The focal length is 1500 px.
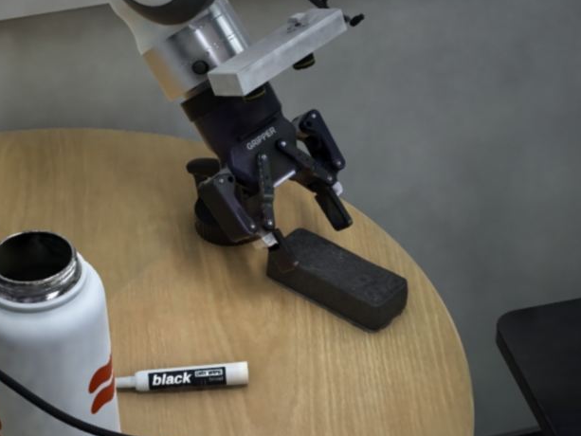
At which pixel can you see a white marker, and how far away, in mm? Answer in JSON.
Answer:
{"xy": [206, 376], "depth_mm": 1225}

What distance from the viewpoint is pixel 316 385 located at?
123.7 cm

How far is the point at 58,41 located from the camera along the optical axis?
1.529 meters

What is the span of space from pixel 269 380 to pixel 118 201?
0.947 ft

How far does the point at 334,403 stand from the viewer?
1220mm

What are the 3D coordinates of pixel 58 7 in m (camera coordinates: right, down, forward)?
(-0.228, -0.207, 1.472)

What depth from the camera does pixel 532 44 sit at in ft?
5.584

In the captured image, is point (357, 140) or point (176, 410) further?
point (357, 140)

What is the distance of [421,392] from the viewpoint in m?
1.229

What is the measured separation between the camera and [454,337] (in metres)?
1.281

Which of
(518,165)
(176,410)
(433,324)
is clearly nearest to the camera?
(176,410)

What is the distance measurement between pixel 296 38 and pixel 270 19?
1.204 ft

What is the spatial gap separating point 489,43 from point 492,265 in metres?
0.340

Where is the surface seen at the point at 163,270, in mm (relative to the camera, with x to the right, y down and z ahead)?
(-115, 48, 1357)

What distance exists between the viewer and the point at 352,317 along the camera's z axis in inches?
50.86

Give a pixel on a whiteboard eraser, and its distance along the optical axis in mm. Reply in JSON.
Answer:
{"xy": [367, 305], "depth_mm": 1273}

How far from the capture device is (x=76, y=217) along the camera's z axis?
55.92 inches

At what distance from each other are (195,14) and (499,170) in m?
0.740
